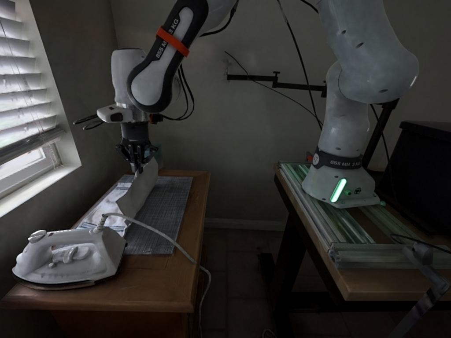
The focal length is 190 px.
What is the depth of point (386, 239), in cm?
51.0
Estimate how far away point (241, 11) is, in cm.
89.0
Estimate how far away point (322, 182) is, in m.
0.560
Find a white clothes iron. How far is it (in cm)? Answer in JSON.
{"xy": [75, 259], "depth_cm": 45.5}
